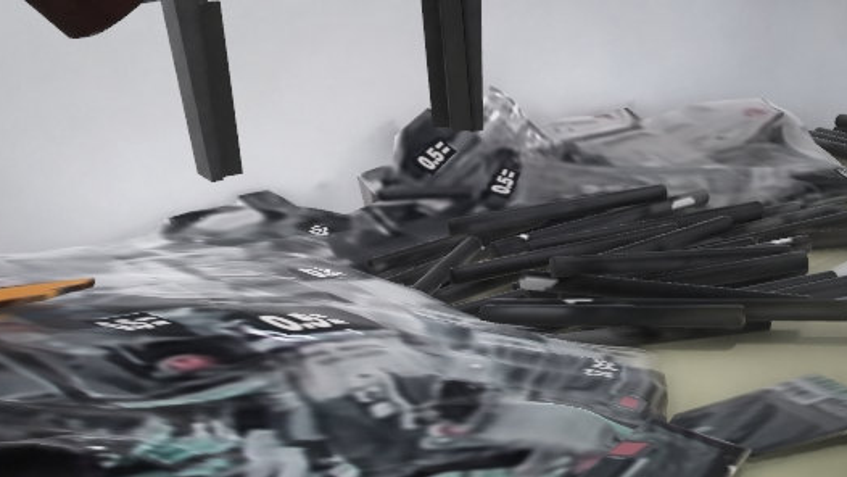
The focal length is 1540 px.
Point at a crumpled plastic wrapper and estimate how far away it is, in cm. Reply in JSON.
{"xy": [392, 192], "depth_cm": 103.9}
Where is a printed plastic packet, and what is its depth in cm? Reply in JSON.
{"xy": [42, 468], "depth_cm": 62.2}
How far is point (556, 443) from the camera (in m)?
0.650
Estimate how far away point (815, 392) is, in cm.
68.2
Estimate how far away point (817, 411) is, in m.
0.663
